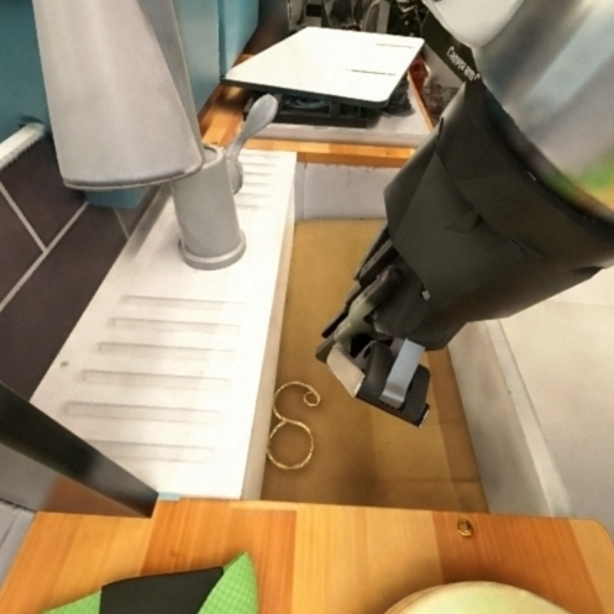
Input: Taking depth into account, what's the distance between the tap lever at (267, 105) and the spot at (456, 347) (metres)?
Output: Around 0.236 m
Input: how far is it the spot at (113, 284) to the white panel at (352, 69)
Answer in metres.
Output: Around 0.371 m
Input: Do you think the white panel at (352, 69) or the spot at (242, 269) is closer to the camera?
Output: The spot at (242, 269)
